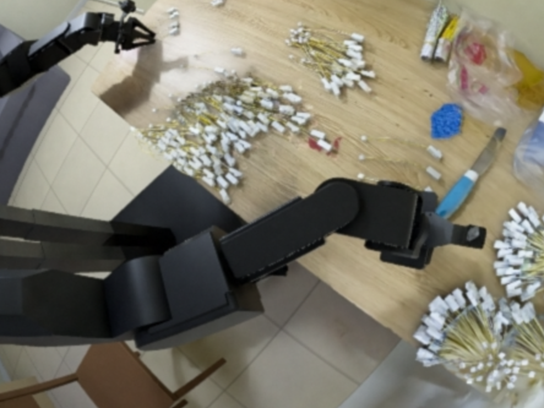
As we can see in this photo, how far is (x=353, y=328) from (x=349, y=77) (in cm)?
102.7

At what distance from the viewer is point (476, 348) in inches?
13.67

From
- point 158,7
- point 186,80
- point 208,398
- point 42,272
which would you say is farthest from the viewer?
point 208,398

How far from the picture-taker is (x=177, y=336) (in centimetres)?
30.4

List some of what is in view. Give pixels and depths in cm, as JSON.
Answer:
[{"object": "blue-handled utensil", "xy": [458, 195], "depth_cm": 42.8}]

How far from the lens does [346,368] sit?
3.759 feet

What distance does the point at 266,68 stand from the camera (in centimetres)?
56.1

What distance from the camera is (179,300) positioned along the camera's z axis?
0.303 m

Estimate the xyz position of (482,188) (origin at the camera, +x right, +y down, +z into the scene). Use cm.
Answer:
(36.1, -1.9, 42.7)

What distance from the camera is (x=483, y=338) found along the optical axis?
348mm

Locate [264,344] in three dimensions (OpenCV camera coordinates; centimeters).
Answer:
(-2.8, 63.6, 125.1)

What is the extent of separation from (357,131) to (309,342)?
101.2 cm

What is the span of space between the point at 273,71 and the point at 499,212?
50.0 cm

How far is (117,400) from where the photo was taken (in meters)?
0.899

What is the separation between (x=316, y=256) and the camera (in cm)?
48.9

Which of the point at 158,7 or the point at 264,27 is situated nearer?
the point at 264,27

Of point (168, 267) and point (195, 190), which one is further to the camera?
point (195, 190)

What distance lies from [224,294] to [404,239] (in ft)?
0.624
